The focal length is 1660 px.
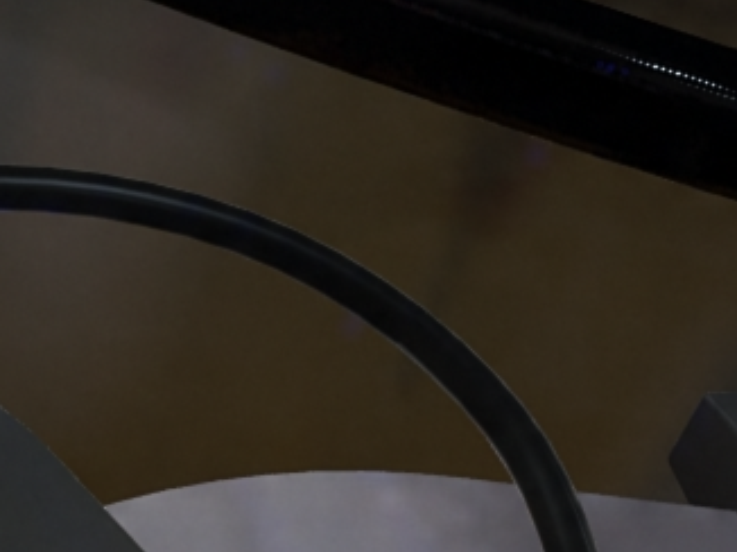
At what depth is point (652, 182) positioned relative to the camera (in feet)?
1.315

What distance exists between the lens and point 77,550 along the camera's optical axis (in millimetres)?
200

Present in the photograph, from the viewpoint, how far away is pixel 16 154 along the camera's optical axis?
0.400m

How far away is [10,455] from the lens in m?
0.203

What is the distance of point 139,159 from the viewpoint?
40.0 cm

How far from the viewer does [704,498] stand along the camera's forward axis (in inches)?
11.14

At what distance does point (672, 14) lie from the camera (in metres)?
0.370

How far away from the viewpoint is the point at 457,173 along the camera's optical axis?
400 millimetres

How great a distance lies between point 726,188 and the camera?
12.73 inches

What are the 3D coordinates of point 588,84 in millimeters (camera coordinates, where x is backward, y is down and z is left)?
(-312, -36, -41)

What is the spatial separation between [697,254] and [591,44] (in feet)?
0.392

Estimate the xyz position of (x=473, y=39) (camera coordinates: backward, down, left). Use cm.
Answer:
(-30.9, -4.4, -1.9)

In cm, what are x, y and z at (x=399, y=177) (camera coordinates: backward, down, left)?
(-40.2, -2.4, -0.7)
